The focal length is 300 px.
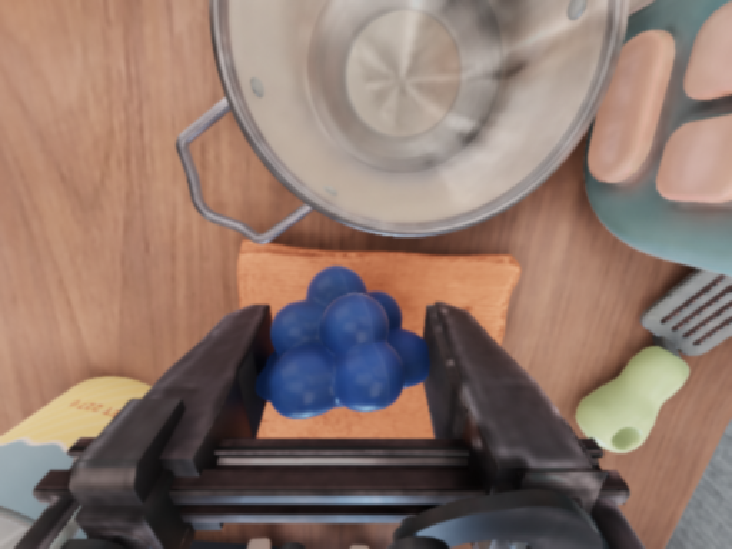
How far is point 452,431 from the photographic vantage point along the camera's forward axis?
63 mm

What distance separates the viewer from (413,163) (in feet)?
0.344

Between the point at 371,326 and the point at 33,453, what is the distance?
0.386ft

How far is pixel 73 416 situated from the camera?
4.35 inches

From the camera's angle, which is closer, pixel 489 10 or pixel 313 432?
pixel 489 10

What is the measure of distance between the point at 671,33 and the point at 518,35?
0.036m

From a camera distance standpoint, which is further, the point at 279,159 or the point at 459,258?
the point at 459,258

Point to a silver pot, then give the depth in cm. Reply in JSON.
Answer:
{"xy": [348, 136], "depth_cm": 10.3}

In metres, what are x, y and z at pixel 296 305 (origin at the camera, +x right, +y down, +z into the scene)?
(-0.018, 0.008, 0.079)

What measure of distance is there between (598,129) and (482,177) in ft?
0.124

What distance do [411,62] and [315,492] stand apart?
4.64 inches

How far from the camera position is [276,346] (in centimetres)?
7.7

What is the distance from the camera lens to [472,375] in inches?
2.44

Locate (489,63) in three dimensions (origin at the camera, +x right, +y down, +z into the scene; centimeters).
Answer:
(3.9, -6.7, 9.7)

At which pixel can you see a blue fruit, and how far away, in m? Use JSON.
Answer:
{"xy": [333, 343], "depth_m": 0.071}

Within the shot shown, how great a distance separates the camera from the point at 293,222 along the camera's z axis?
8.7 centimetres

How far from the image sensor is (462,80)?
10.0 centimetres

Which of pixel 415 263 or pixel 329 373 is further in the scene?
pixel 415 263

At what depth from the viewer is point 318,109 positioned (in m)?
0.099
